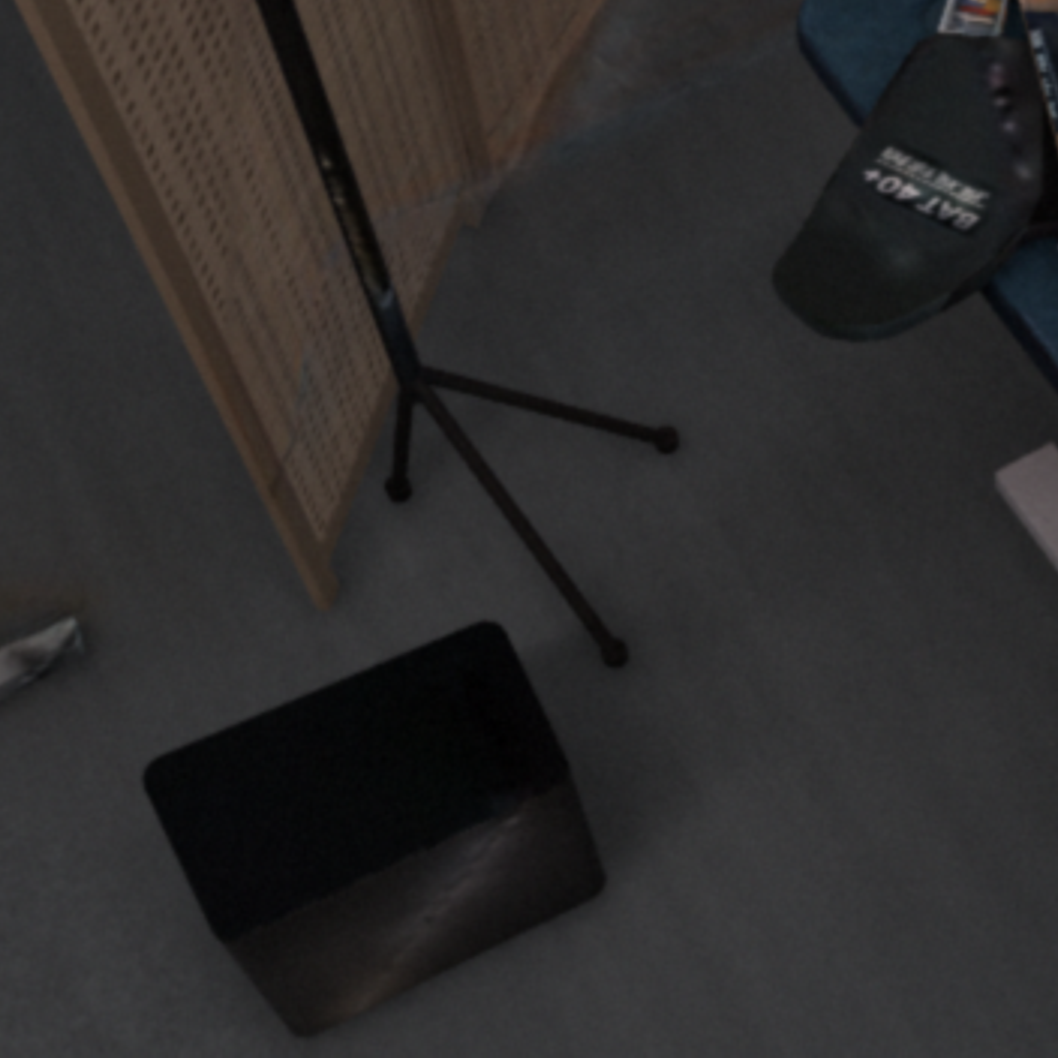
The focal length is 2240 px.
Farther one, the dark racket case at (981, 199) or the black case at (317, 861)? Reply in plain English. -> Farther: the black case
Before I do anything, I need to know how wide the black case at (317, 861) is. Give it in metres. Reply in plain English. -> That'd be about 0.32 m.
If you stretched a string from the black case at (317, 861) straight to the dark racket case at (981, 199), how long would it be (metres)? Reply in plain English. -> It comes to 0.79 m.
